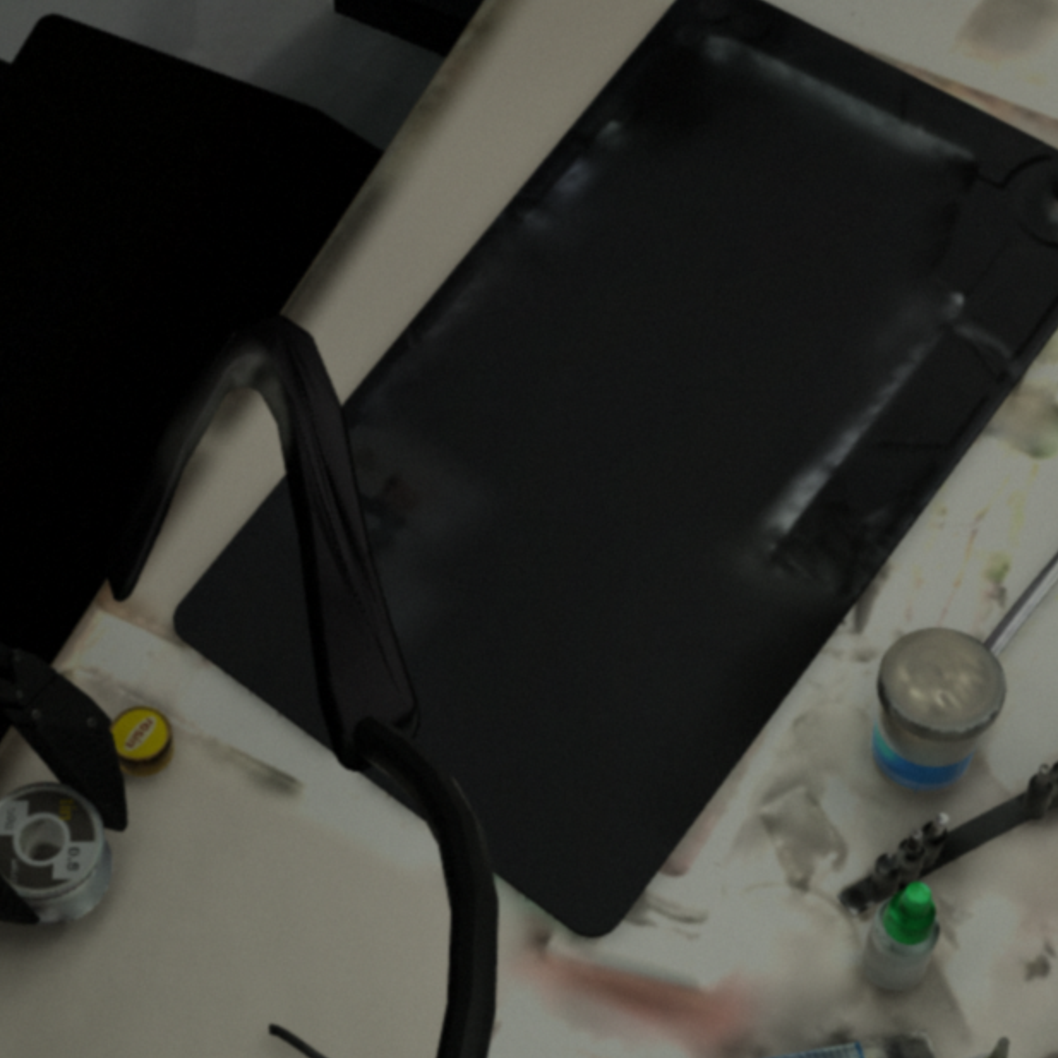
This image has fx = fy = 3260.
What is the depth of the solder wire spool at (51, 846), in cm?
146.7
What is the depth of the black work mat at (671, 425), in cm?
165.8
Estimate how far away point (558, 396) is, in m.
1.598
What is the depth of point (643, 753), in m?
1.498
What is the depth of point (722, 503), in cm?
155.9
